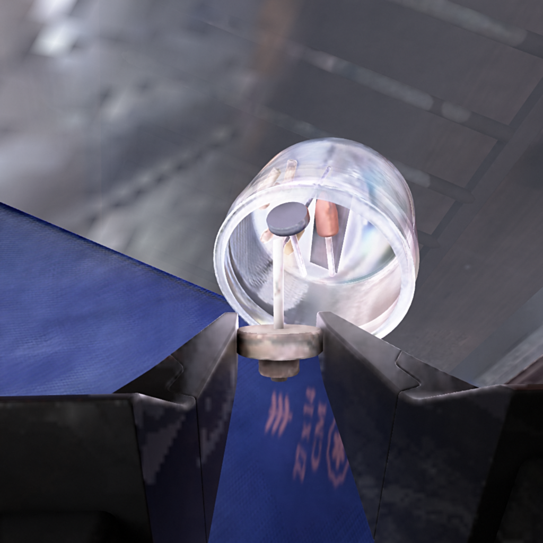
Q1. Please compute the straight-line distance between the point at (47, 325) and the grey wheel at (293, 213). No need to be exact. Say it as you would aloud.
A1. five inches

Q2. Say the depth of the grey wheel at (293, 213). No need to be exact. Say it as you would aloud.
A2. six inches

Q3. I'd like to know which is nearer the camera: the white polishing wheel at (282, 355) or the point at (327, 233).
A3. the white polishing wheel at (282, 355)

